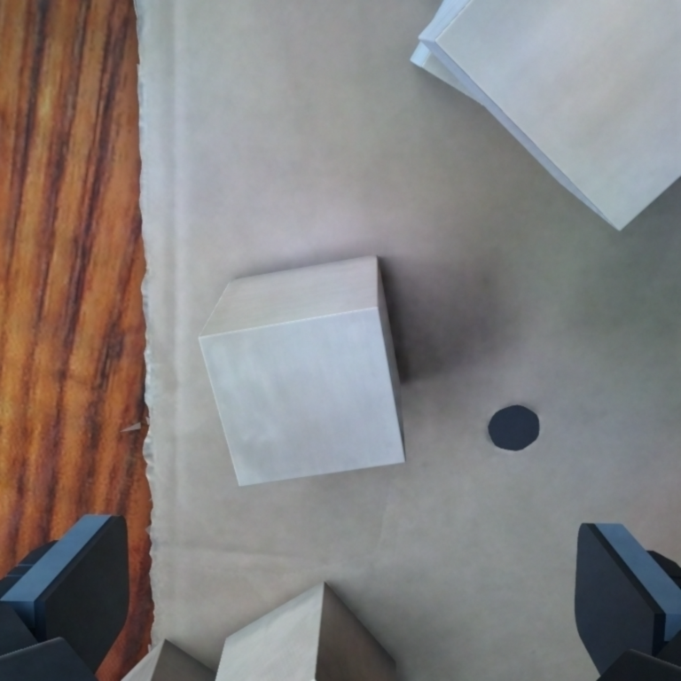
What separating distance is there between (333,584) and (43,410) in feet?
0.51

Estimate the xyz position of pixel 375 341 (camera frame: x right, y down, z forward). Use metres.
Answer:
(0.011, 0.000, 0.244)

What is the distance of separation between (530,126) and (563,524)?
0.23 m

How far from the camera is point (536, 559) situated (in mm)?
346

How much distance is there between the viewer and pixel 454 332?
0.31 metres

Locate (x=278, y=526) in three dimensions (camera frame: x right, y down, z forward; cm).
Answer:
(-2.8, 8.5, 34.6)

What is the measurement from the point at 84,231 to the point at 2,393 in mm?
86

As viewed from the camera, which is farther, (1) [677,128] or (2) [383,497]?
(2) [383,497]

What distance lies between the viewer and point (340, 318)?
0.792ft

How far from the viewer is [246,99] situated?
27.6cm

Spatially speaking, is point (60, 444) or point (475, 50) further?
point (60, 444)

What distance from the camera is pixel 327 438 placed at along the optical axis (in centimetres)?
25.8

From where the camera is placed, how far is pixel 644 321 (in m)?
0.30

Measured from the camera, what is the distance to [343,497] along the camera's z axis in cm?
33.9

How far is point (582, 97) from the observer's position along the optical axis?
0.16 meters

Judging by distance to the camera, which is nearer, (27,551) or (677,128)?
(677,128)

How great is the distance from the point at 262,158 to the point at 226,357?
0.271 ft
